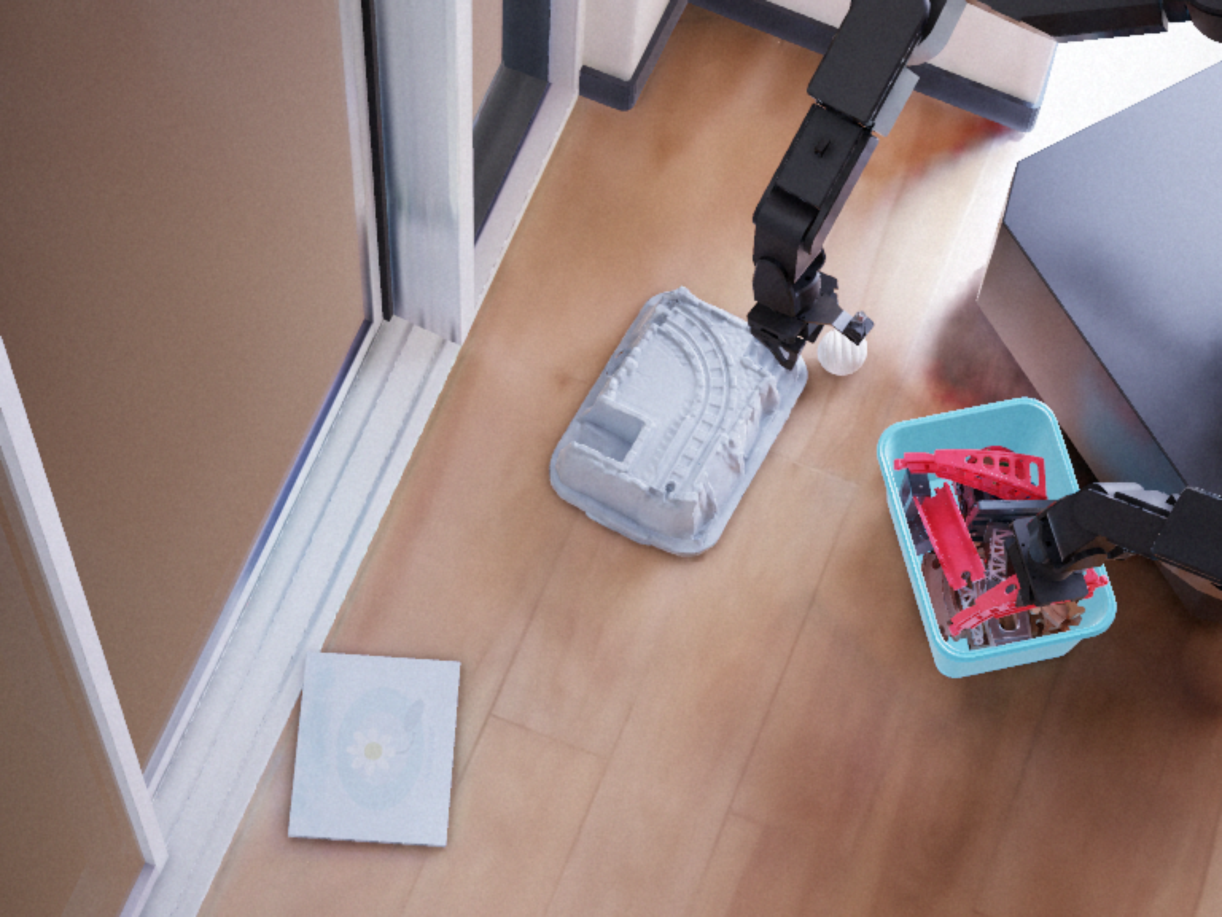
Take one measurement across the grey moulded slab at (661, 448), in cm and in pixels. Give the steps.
Real size ≈ 30.7 cm
Endpoints: (615, 530), (738, 316)
Size in pixels = sqrt((738 - 615)^2 + (530 - 316)^2) = 247 px
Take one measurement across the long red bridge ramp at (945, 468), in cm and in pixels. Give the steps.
Real size ≈ 18.2 cm
Endpoints: (892, 463), (1044, 480)
Size in pixels = sqrt((1044 - 892)^2 + (480 - 463)^2) = 153 px
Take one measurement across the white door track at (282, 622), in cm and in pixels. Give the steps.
Real size ≈ 10.7 cm
Endpoints: (244, 605), (322, 641)
Size in pixels = sqrt((322 - 244)^2 + (641 - 605)^2) = 86 px
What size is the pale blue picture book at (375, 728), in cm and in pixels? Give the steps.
Real size ≈ 22.9 cm
Endpoints: (366, 842), (381, 655)
Size in pixels = sqrt((381 - 366)^2 + (842 - 655)^2) = 188 px
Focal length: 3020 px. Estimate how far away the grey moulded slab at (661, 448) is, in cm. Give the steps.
Distance = focal length * real size / size in pixels = 3020 * 30.7 / 247 = 375.4 cm
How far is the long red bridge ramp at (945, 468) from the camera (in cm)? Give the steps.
Distance = focal length * real size / size in pixels = 3020 * 18.2 / 153 = 359.2 cm
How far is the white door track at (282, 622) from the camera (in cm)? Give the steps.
Distance = focal length * real size / size in pixels = 3020 * 10.7 / 86 = 375.7 cm
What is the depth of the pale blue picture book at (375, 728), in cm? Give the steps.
Distance = focal length * real size / size in pixels = 3020 * 22.9 / 188 = 367.9 cm
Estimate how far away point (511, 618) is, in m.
3.64
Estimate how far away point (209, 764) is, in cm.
354.3
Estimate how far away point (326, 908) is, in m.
3.48
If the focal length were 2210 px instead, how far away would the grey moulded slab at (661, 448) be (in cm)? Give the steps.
Distance = focal length * real size / size in pixels = 2210 * 30.7 / 247 = 274.7 cm
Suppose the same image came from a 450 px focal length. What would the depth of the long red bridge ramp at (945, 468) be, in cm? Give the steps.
Distance = focal length * real size / size in pixels = 450 * 18.2 / 153 = 53.5 cm
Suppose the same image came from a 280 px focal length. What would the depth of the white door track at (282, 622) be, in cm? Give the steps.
Distance = focal length * real size / size in pixels = 280 * 10.7 / 86 = 34.8 cm
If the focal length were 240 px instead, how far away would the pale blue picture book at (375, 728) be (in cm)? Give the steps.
Distance = focal length * real size / size in pixels = 240 * 22.9 / 188 = 29.2 cm
